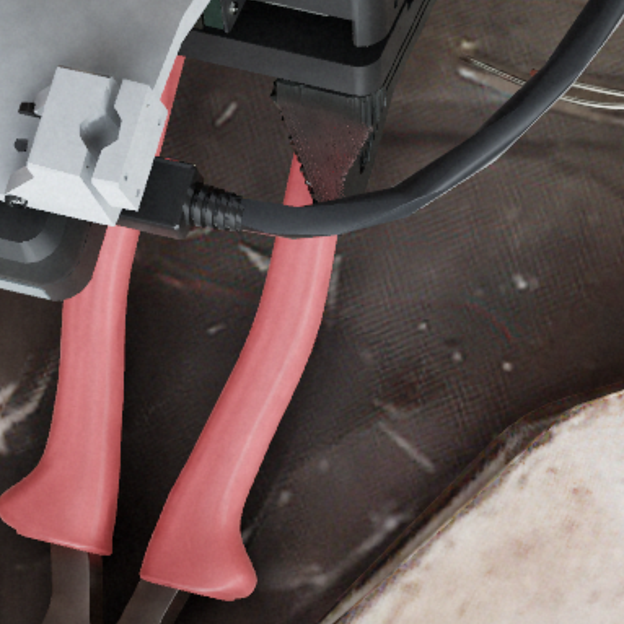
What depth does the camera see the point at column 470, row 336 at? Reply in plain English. Roughly 85.2 cm from the viewpoint.
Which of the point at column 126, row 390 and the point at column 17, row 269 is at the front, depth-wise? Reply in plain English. I'd say the point at column 17, row 269.
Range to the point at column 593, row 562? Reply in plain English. Close to 80.9 cm.
